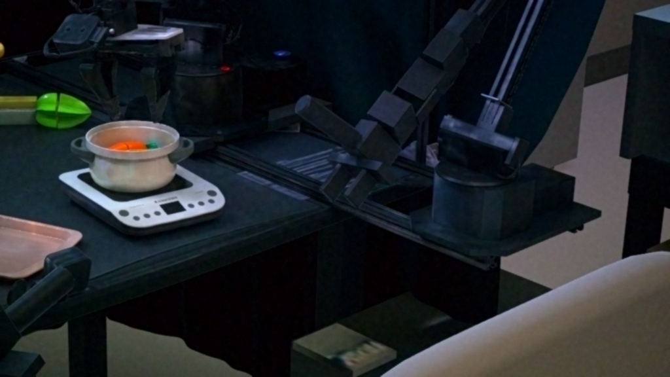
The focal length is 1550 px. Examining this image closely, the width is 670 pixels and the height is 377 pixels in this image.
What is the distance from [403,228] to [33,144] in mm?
579

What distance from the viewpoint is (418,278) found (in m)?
2.246

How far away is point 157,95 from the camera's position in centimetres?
187.5

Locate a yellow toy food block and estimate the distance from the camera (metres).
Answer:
[19,102], 2.241 metres

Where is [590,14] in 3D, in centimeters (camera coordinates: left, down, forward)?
(-33.0, -22.5, 200.7)

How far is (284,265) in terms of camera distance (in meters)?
2.474

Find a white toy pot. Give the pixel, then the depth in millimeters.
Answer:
[150,169], 1905 millimeters

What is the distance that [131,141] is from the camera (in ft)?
6.551

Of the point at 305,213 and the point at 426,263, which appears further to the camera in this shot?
the point at 426,263

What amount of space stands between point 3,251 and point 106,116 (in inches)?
20.42

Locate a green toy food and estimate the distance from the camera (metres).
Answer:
(76, 115), 2.232 metres

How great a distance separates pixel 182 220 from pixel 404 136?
12.64 inches

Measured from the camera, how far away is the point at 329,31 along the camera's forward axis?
7.502 ft

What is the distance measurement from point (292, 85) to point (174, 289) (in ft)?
1.871

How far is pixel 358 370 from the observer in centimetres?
202.8

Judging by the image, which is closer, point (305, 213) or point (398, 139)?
point (398, 139)

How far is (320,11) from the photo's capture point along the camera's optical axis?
2.286m

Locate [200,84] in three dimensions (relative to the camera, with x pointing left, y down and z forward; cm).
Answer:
(18.6, -14.4, 214.6)

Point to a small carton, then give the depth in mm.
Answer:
(350, 351), 2070 mm

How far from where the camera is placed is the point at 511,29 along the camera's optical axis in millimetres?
2034
